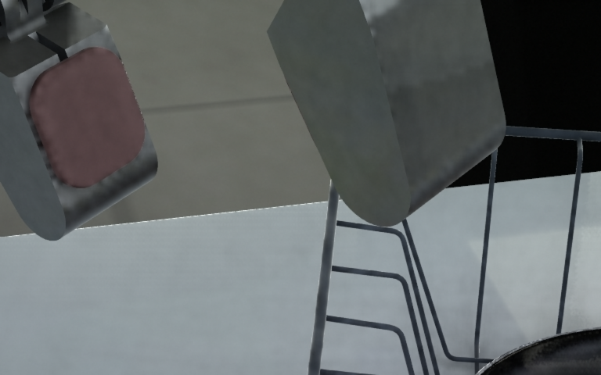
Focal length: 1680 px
Question: Point <541, 172> or the black wire rack at <325, 266>, which one's closer? Reply in plain English.
Answer: The black wire rack at <325, 266> is nearer the lens.

Question: Which lies at the greater depth: point <444, 130> or point <30, 139>? Reply in plain English.
Answer: Point <30, 139> is the more distant one.

Question: If I'm looking through this camera, how far away is point <42, 26>? Roughly is fine. Reply in plain English.
Answer: It's about 42 centimeters away.

Question: the depth at point <574, 319>? Roughly is fine. Reply in plain English.
Answer: 66 centimeters from the camera.

Question: Work out how far point <456, 369> is from the camera's viewpoint. Roughly is fine. Reply in plain English.
Answer: I'd say 63 centimeters.

Question: Using depth, how far is point <541, 172> from the black wire rack at <325, 266>? Roughly is fine. Reply in plain English.
Answer: They're about 54 centimeters apart.

Question: Given 30 centimeters, is point <125, 79> nearer the camera than that? Answer yes or no.
Answer: no

Question: Between point <574, 319> and point <456, 369>, how far is it? Roughly is fine. Reply in plain English.
Answer: About 6 centimeters apart.

